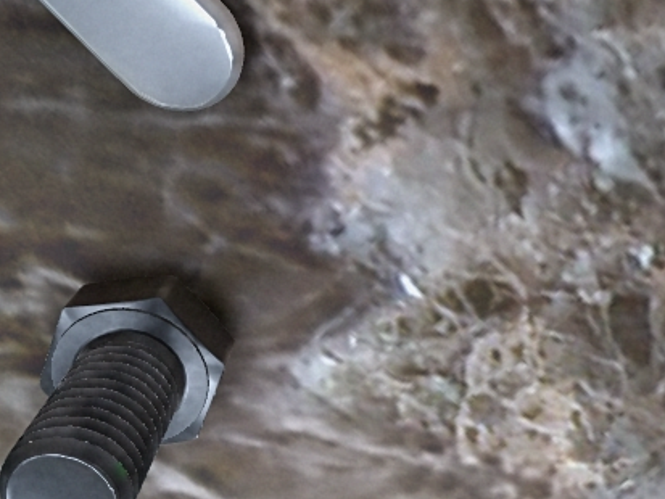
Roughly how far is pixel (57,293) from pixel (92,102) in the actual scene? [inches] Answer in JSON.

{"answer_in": 1}

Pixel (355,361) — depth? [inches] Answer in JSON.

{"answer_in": 5}

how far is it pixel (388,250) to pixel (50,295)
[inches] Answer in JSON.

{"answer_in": 2}

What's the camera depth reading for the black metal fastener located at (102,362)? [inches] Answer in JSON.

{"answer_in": 4}

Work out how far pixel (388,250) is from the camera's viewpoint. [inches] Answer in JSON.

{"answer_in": 5}

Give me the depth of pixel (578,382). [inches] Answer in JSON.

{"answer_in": 5}

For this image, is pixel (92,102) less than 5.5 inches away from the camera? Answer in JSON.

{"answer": true}

